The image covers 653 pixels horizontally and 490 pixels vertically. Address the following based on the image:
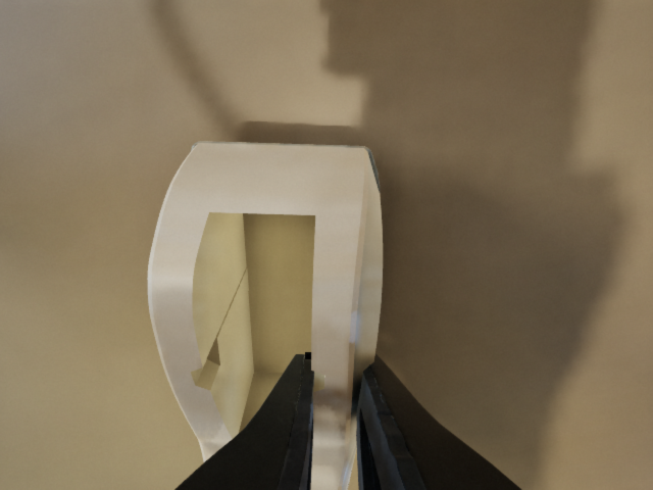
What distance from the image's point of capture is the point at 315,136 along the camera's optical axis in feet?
0.44

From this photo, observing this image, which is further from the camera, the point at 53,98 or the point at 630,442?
the point at 630,442

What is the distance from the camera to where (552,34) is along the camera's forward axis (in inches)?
4.57

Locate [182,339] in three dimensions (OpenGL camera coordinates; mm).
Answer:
(-27, -18, -68)

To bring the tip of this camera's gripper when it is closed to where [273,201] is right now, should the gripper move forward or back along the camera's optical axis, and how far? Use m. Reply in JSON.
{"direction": "back", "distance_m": 0.020}

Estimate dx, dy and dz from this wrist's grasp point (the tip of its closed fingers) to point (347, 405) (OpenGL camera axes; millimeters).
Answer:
(2, -2, 14)

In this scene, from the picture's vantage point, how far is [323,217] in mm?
73

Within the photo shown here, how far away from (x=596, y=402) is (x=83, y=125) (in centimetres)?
24.8

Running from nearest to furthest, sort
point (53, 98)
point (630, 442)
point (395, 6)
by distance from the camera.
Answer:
point (395, 6) < point (53, 98) < point (630, 442)

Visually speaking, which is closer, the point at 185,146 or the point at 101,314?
the point at 185,146

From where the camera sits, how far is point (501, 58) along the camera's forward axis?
0.394 feet

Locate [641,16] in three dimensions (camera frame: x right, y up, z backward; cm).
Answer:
(9.8, 7.1, -11.2)

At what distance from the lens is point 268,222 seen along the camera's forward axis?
0.10m

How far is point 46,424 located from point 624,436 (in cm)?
29.9

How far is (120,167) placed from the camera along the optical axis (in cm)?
14.6

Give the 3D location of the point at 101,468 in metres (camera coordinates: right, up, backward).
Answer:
(-0.132, -0.131, -0.213)

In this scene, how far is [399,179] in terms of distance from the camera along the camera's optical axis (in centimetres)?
13.7

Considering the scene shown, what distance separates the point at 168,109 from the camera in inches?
5.36

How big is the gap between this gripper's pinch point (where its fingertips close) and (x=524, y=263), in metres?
0.09

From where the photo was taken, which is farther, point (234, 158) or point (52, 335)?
point (52, 335)

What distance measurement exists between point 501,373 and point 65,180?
20.6 cm

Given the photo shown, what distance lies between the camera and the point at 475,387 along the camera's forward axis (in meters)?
0.17

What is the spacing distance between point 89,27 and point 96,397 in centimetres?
17.5

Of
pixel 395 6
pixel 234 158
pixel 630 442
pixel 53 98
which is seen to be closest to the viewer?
pixel 234 158

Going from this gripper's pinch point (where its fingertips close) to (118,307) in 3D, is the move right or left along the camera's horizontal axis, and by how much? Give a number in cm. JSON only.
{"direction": "left", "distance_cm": 10.0}

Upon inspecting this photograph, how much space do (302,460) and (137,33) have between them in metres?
0.14

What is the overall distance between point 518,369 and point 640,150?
0.10 metres
